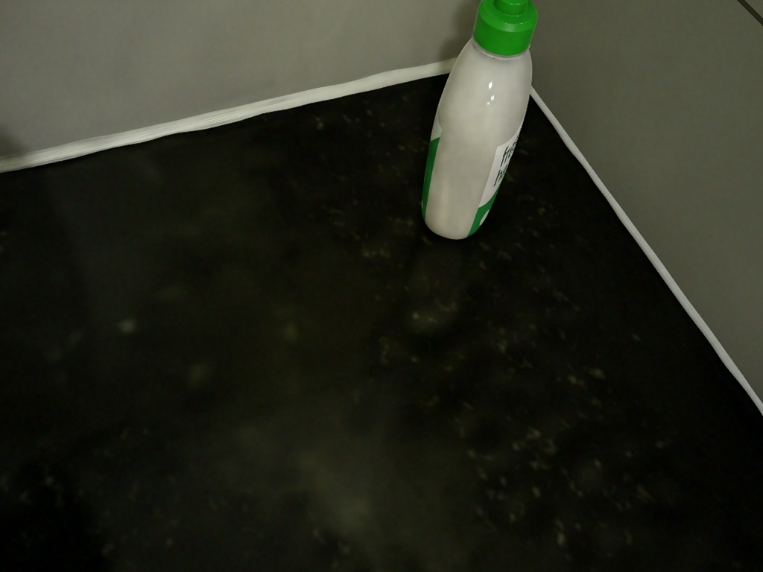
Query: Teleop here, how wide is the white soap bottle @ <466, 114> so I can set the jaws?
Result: 4.5 cm
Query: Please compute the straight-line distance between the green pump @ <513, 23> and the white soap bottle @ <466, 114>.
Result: 4.9 cm
